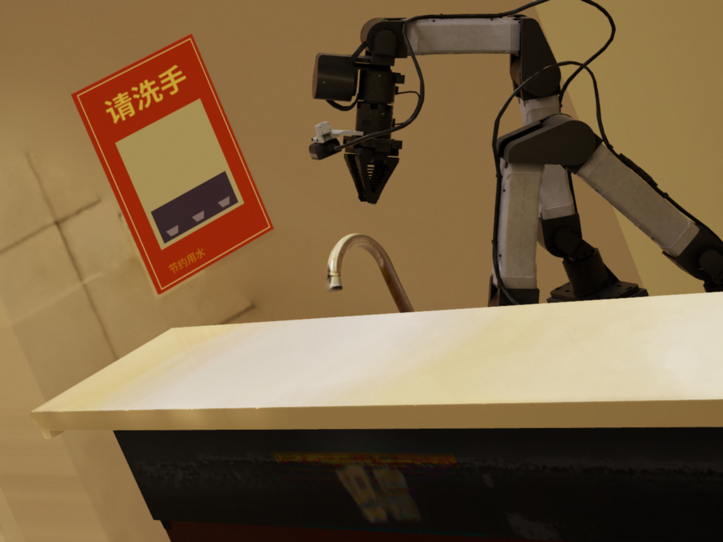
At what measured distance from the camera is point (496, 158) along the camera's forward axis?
3484 millimetres

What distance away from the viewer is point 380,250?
3.847 meters

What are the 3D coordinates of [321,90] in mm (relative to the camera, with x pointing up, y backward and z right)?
(279, -3866, -63)

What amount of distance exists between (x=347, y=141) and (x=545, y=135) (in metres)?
0.548

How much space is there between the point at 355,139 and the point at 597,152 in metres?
0.474

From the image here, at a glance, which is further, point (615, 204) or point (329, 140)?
point (329, 140)

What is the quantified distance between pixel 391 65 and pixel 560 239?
389 millimetres

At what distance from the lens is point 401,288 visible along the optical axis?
3870 mm

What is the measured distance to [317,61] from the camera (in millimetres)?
3870

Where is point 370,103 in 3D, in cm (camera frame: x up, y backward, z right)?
(26.1, -388.7, 1.4)

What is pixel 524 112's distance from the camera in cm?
393.6

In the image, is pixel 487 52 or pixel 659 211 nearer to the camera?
pixel 659 211

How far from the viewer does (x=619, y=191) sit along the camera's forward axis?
3.503 m

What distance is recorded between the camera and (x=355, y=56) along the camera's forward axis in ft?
12.643

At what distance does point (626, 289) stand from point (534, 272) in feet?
1.536

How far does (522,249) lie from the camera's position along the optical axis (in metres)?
3.495
